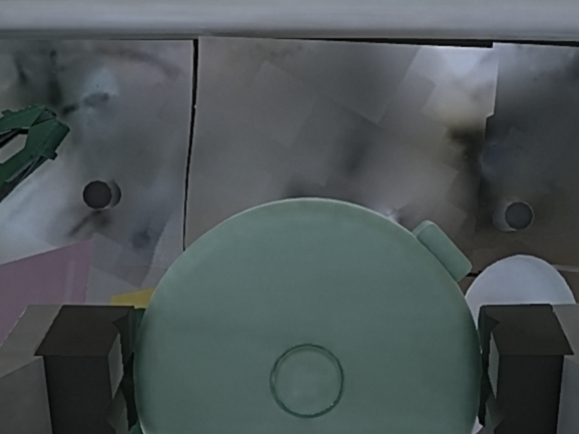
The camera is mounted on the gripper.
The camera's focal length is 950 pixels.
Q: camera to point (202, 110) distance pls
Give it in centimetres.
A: 24 centimetres
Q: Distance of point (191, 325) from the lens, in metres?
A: 0.13 metres
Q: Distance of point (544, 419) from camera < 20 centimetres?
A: Yes
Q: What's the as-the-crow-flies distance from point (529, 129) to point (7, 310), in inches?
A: 5 inches
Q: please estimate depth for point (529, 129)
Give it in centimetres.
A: 24 centimetres
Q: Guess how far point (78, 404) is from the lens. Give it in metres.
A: 0.12 metres
